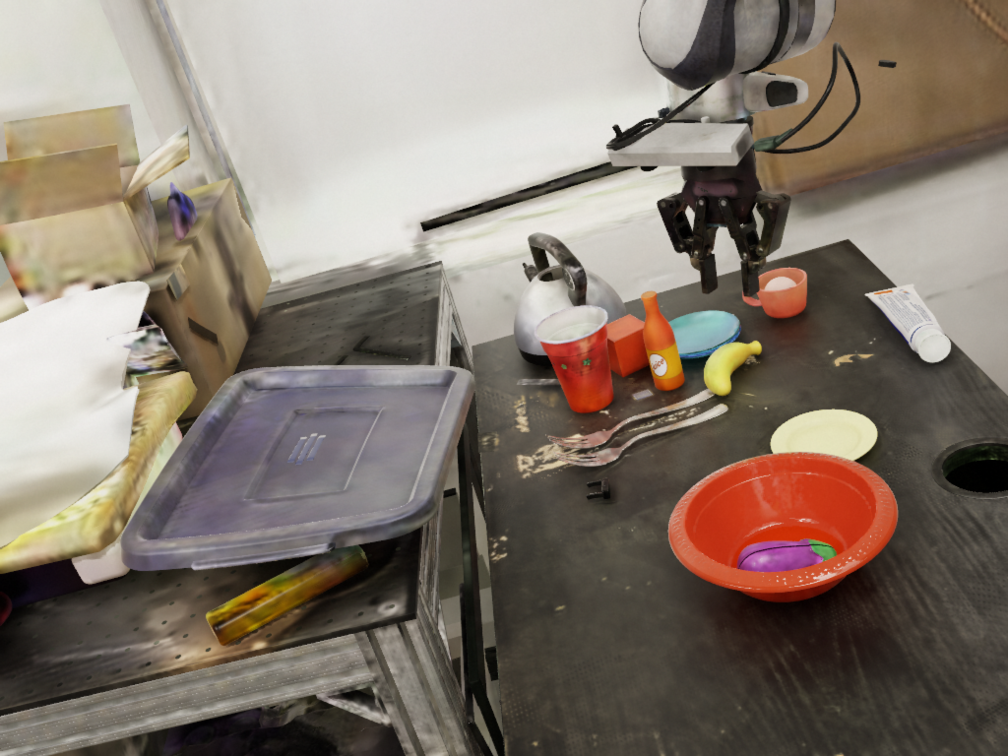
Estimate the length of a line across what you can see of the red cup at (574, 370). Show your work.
True span: about 11.4 cm
Opposite edges: (570, 307), (577, 412)
Apparent span = sqrt((577 - 570)^2 + (412 - 307)^2) = 105 px
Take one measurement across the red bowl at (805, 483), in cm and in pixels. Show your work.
True span: about 17.3 cm
Opposite edges: (668, 527), (895, 527)
Apparent span = 895 - 668 = 227 px
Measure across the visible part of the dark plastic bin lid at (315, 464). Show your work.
True span: about 26.7 cm
Opposite edges: (160, 471), (453, 458)
Apparent span = sqrt((453 - 160)^2 + (471 - 458)^2) = 293 px
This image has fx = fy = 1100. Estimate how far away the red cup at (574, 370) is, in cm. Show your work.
Depth = focal length * true span / apparent span = 1100 * 11.4 / 105 = 119.4 cm
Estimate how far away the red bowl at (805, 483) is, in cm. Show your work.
Depth = focal length * true span / apparent span = 1100 * 17.3 / 227 = 83.8 cm
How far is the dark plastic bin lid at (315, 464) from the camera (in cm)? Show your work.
Depth = focal length * true span / apparent span = 1100 * 26.7 / 293 = 100.2 cm
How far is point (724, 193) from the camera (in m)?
1.084
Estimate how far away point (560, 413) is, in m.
1.207
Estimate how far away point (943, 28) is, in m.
1.533
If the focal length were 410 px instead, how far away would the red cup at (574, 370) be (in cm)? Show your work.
Depth = focal length * true span / apparent span = 410 * 11.4 / 105 = 44.5 cm
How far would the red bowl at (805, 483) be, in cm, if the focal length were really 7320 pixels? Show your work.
Depth = focal length * true span / apparent span = 7320 * 17.3 / 227 = 557.9 cm
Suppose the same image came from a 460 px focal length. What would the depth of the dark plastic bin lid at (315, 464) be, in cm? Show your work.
Depth = focal length * true span / apparent span = 460 * 26.7 / 293 = 41.9 cm
